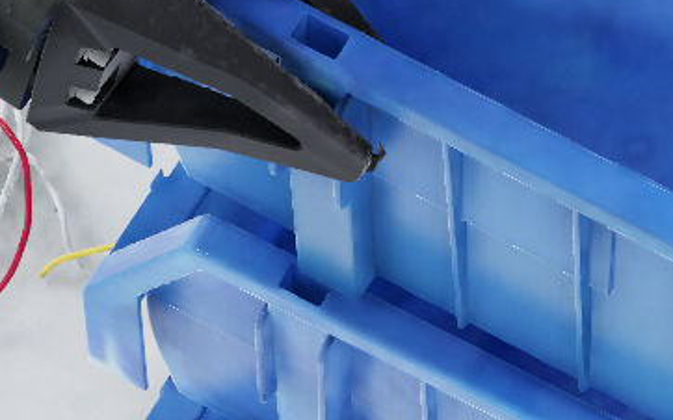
Which is nearer to us in this shot, point column 562, row 171 or point column 240, row 367? Format: JSON
=> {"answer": "point column 562, row 171"}
In this photo, does point column 315, row 326 lie less than 0.6 meters from the point the shot was taken from? Format: JSON
=> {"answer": false}
Depth reading at point column 525, row 262 in m? Format: JSON
=> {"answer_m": 1.088}
How far are point column 315, row 326 and point column 132, row 270 from each other in m? Format: JSON
=> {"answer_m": 0.057}
Distance from point column 240, row 367 to point column 562, row 171 in m? Format: JSON
=> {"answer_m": 0.211}
